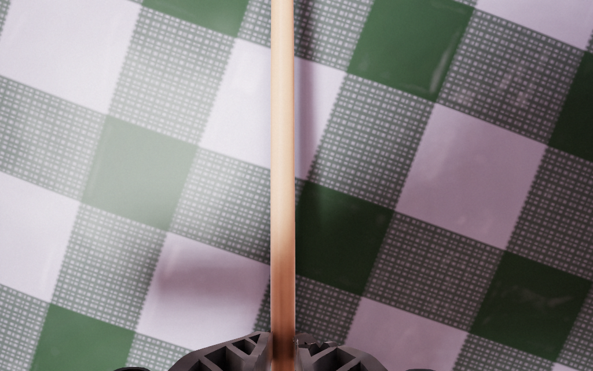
**How much distance separates the camera from the wooden chopstick at <279, 207>, in centimeters? A rough figure will do. Answer in a sentence.**
It's roughly 17 cm from the lens.

**I want to know how far the surface at <287, 135> is from the camera. [centimeters] A rough figure will do. Tell me briefly.**
Close to 17 cm.

**Work out how far the surface at <273, 265> is from the camera's viewpoint. [centimeters] A rough figure will do. Answer in a sentence.**
The camera is 17 cm from the surface at <273, 265>.

**What depth would a depth sensor at the camera report for the surface at <278, 141>, in centimeters? A rough figure will do. Tell me briefly.**
Roughly 17 cm from the viewpoint.

**Please tell me the depth of the surface at <328, 353> as seen from the camera. [centimeters] A rough figure will do. Tell me briefly.**
Somewhere near 15 cm.

**depth from camera for the surface at <237, 348>
[centimeters] A rough figure will do. Tell me briefly.**
Maybe 15 cm.

**what's the real distance the surface at <328, 353> to the wooden chopstick at <279, 207>
[centimeters] A rough figure will do. Answer in a sentence.**
I'd say 4 cm.

